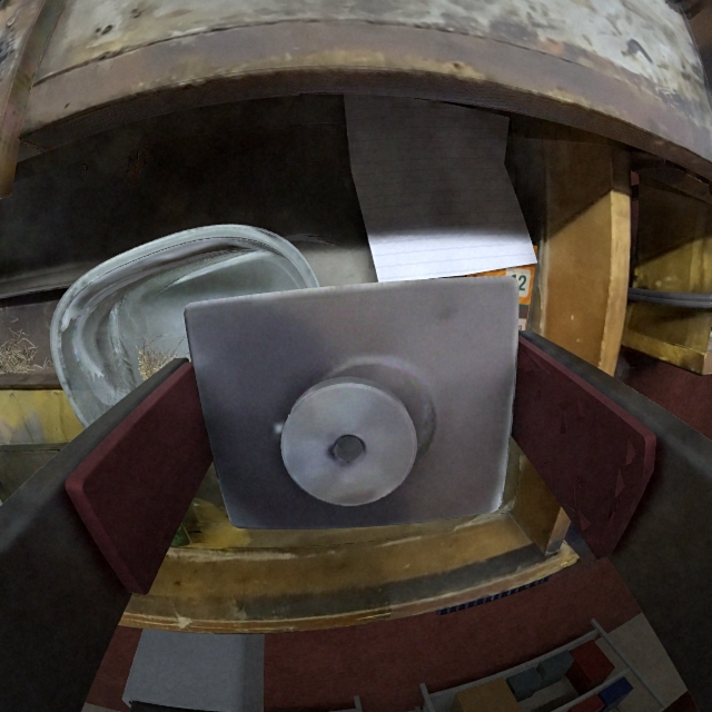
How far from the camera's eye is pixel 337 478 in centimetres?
6.6

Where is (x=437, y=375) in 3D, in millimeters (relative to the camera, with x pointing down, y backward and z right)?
(4, -68, 15)

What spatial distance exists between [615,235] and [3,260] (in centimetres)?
39.6

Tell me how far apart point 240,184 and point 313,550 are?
10.14 inches

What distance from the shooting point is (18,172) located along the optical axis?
15.9 centimetres

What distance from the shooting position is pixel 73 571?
0.030 metres

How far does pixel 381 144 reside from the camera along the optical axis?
7.51 inches

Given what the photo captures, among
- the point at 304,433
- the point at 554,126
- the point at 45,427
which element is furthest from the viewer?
the point at 45,427

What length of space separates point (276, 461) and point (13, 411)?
305 millimetres

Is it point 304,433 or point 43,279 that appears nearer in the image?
point 304,433

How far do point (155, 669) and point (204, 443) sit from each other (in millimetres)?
434

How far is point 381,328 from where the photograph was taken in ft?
0.217

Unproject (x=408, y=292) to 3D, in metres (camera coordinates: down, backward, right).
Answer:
(-0.011, -0.065, 0.009)

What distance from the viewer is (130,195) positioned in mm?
184

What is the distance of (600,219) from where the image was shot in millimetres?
159

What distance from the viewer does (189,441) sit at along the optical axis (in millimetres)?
64

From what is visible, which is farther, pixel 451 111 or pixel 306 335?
pixel 451 111

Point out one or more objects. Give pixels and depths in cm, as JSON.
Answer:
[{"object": "grey metal plate", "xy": [338, 431], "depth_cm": 6.5}, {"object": "lined paper sheet", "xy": [448, 178], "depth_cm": 19.9}]
